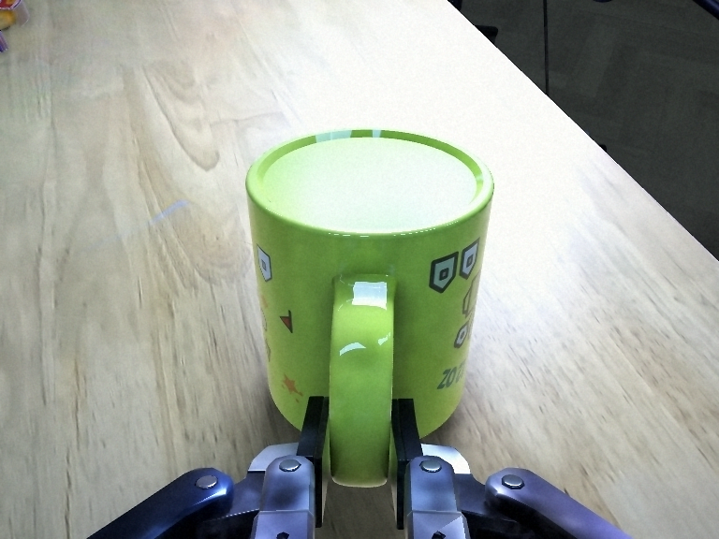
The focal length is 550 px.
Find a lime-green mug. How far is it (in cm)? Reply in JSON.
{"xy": [405, 216], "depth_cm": 16.8}
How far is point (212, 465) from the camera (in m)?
0.227
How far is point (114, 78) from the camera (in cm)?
41.6
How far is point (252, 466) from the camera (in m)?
0.143
